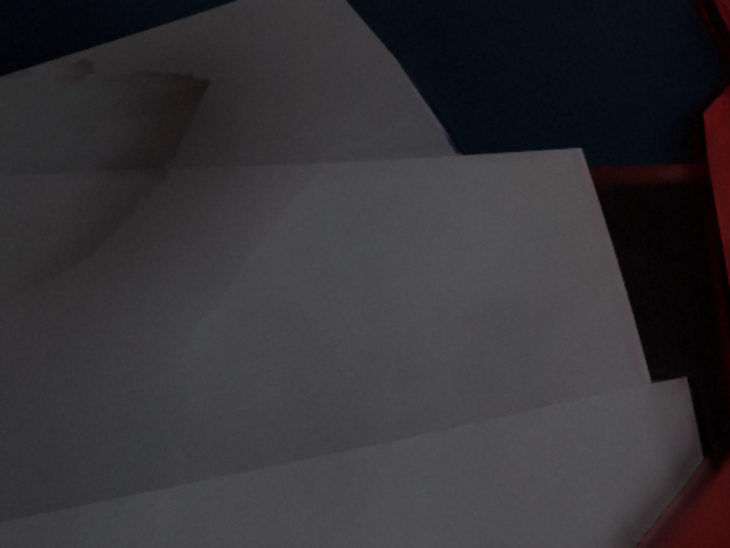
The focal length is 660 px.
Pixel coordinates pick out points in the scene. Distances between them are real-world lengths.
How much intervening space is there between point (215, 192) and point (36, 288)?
34 millimetres

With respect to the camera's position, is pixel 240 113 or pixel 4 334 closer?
pixel 4 334

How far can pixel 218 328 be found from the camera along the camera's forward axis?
114mm

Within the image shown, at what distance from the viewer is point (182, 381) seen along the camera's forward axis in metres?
0.110

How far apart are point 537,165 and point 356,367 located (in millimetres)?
57

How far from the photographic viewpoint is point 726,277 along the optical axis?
0.435ft

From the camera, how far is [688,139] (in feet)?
0.482

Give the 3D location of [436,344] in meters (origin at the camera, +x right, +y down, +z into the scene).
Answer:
(0.013, 0.013, 0.118)

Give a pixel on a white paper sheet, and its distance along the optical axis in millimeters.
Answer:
(243, 81), 135 millimeters

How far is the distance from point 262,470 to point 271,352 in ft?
0.064

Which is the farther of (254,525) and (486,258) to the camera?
(486,258)

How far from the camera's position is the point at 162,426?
10.7cm

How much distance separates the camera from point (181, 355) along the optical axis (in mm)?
111

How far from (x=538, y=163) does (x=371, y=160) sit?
35 millimetres

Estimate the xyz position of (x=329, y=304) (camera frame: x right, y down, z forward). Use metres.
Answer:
(-0.006, 0.005, 0.118)

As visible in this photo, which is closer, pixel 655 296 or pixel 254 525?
pixel 254 525

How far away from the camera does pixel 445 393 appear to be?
0.115 metres

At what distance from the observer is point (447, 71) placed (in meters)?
0.147
